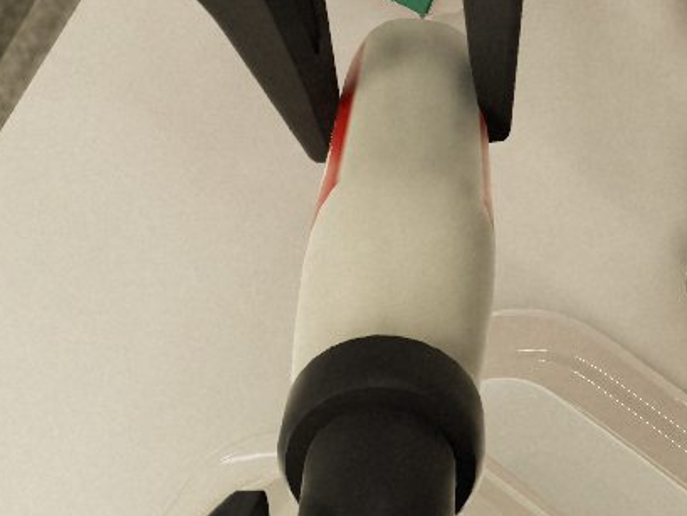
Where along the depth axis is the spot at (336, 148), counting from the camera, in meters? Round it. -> Roughly 0.16 m from the viewpoint.
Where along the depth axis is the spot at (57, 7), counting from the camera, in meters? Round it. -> Roughly 1.28 m from the viewpoint.
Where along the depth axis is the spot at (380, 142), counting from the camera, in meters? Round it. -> Roughly 0.15 m from the viewpoint.
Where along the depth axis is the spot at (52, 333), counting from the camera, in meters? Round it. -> Roughly 0.43 m from the viewpoint.
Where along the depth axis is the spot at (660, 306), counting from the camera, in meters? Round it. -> Roughly 0.35 m from the viewpoint.
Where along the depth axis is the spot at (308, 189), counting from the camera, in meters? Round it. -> Roughly 0.38 m from the viewpoint.
